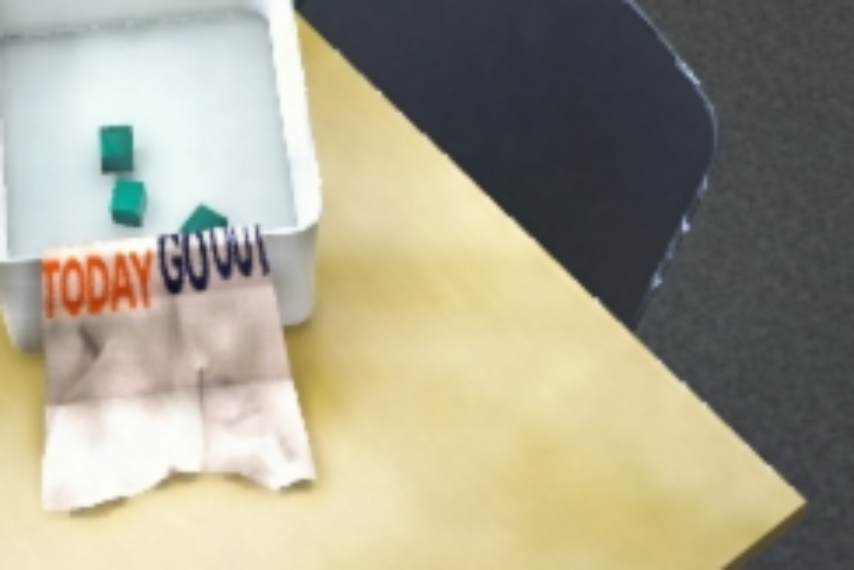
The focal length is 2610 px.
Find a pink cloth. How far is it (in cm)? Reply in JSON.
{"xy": [159, 382], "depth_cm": 221.9}
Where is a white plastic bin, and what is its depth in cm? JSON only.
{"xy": [211, 99], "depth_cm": 243.7}
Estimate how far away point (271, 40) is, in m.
2.479
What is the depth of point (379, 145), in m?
2.403
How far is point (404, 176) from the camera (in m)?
2.380
